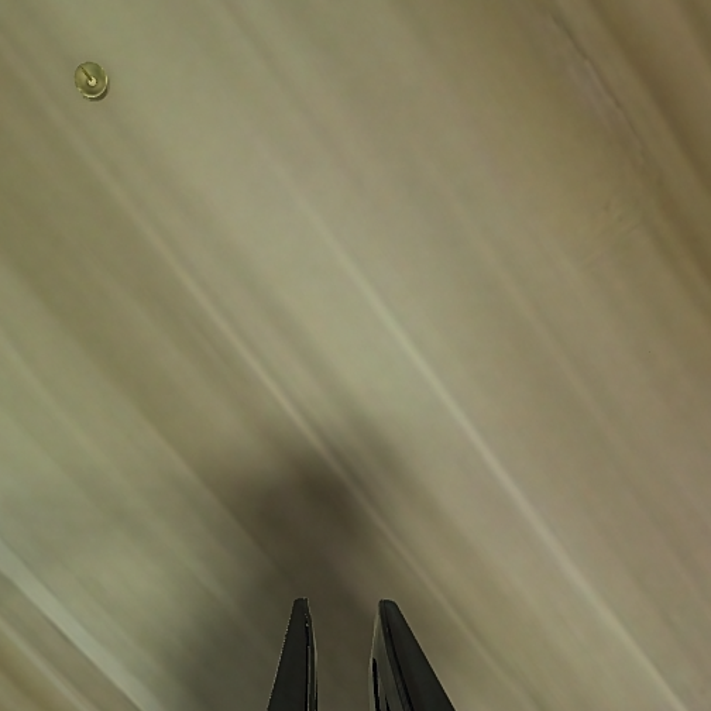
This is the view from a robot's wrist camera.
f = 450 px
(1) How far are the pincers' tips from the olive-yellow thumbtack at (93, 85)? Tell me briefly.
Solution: My estimate: 17.5 centimetres.
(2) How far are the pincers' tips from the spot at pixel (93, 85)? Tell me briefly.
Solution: My estimate: 17.5 centimetres.
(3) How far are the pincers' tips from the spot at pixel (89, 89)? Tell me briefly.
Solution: My estimate: 17.5 centimetres.
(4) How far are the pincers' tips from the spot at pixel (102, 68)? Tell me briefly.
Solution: My estimate: 17.7 centimetres.
